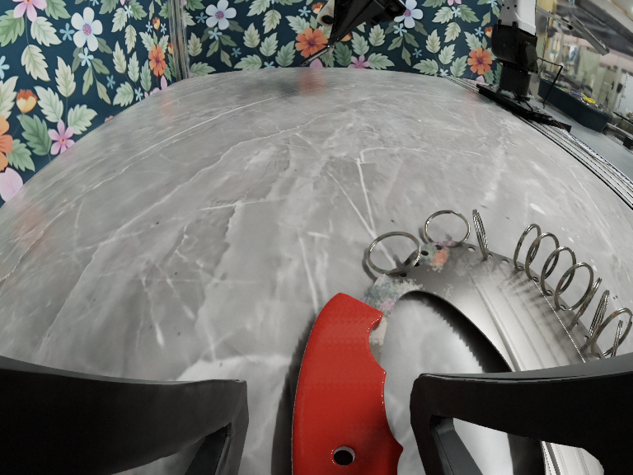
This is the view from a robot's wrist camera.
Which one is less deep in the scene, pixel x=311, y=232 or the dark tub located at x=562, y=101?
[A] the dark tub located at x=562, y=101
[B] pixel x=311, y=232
B
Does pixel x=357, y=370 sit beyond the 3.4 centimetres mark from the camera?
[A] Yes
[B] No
A
